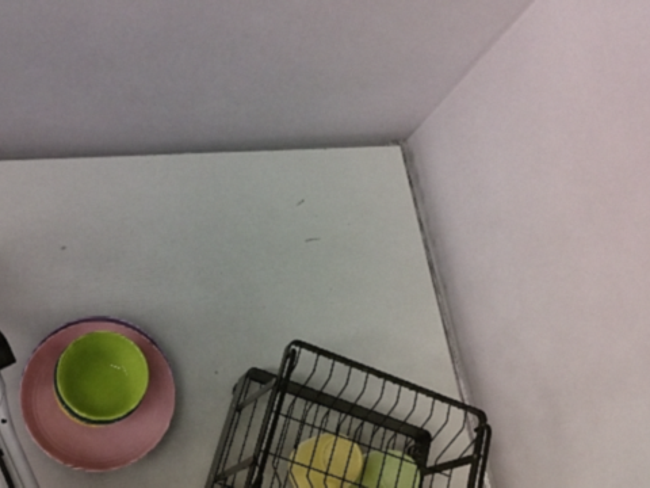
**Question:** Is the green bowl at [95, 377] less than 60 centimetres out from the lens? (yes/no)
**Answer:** No.

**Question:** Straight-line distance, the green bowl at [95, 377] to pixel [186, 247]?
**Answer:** Approx. 26 centimetres.

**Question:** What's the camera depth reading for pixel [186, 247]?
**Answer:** Approx. 136 centimetres.

